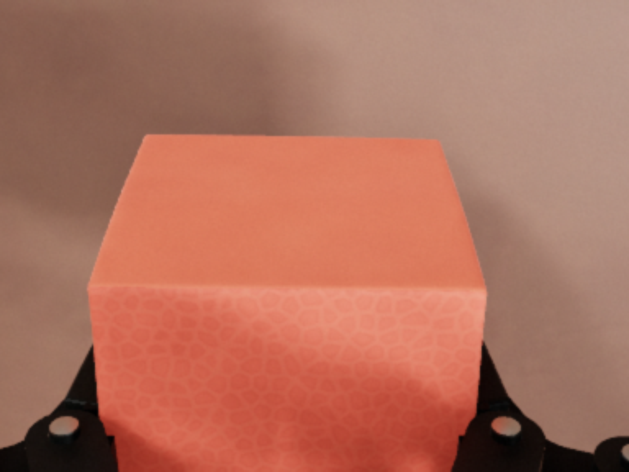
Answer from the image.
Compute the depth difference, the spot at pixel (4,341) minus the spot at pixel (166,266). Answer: 13.4cm
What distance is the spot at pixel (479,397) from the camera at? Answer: 15.4cm
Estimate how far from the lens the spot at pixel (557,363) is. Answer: 28.1cm
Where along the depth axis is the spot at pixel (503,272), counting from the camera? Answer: 26.7cm
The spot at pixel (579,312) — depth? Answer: 27.3cm
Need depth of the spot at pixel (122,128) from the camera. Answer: 24.8cm
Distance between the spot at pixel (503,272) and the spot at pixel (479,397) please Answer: 11.7cm
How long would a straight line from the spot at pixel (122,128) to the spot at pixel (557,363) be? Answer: 14.4cm
